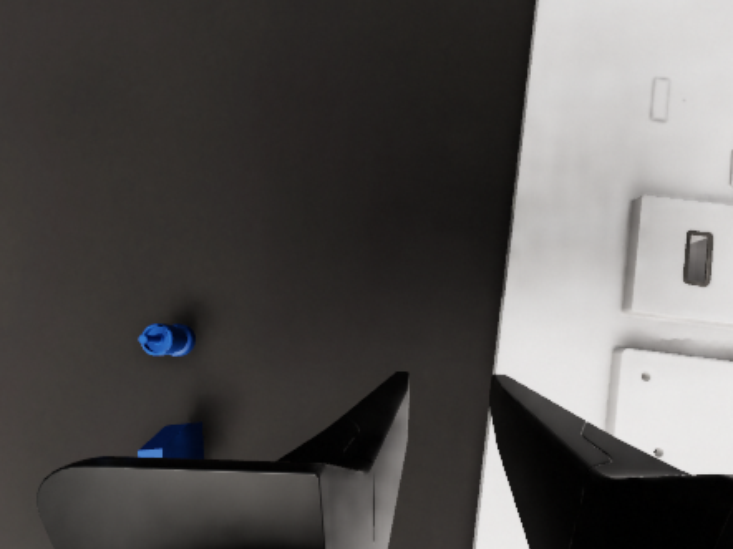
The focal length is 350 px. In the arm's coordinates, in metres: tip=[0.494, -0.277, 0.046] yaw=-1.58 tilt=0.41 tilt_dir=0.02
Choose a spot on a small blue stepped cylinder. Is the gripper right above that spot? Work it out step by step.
Small blue stepped cylinder: pixel (176, 337)
Where the gripper would land: (439, 375)
Gap right in the image ≈ -0.111 m
Gap up in the image ≈ 0.014 m
Image right, in the arm's axes = (cos(yaw), sin(yaw)) = (cos(-1.58), sin(-1.58)) = (-0.009, -1.000)
Image up, in the arm's axes = (-sin(yaw), cos(yaw)) = (1.000, -0.009)
Move = gap right × image right + gap up × image up = -0.111 × (-0.009, -1.000) + 0.014 × (1.000, -0.009) = (0.015, 0.111) m
Goal = tip + move = (0.494, -0.277) + (0.015, 0.111) = (0.509, -0.166) m
Distance to move = √(0.015² + 0.111²) = 0.112 m
Lined up (within 0.02 m)? 0.112 ≥ 0.02, so no
